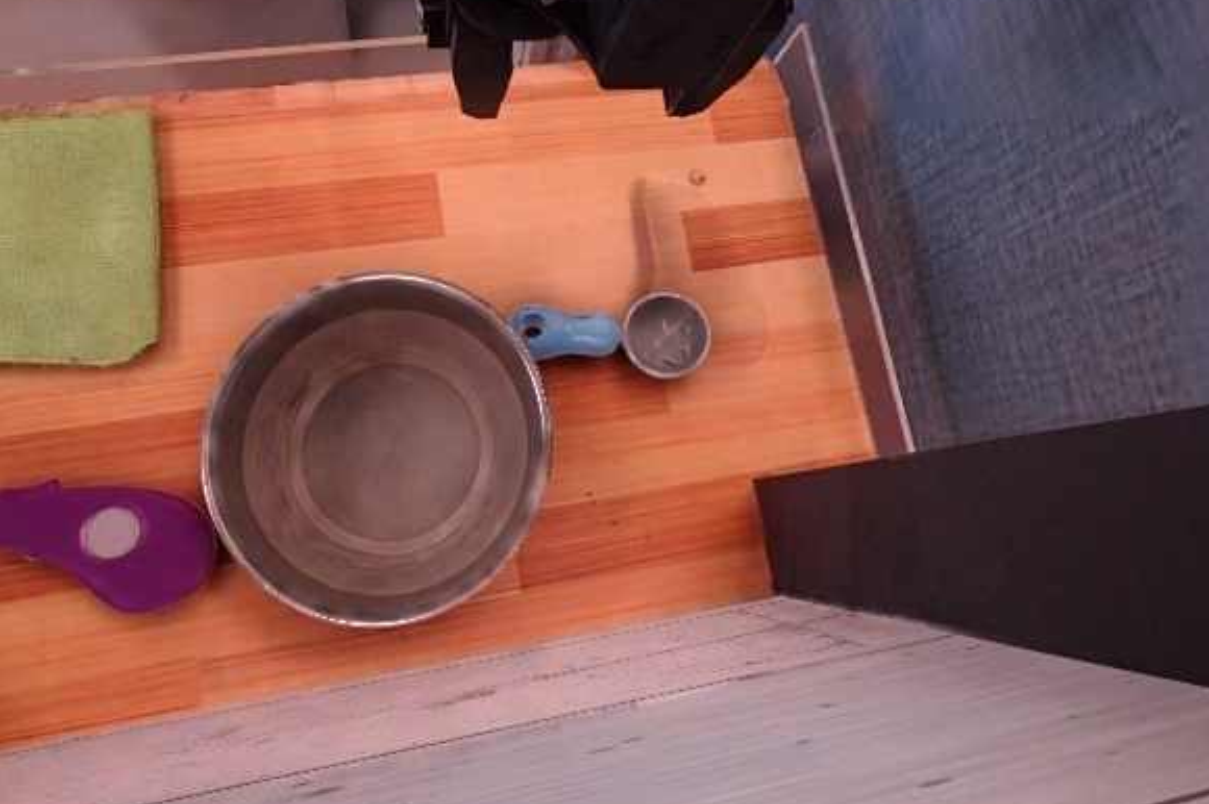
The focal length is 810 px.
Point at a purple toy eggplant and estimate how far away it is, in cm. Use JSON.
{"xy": [121, 534], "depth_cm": 29.6}
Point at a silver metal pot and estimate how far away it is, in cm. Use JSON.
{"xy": [332, 419], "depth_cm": 32.5}
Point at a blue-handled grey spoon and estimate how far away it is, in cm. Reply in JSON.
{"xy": [657, 342], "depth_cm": 35.1}
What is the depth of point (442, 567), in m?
0.307
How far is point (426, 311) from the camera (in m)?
0.319
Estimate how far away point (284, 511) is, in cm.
30.9
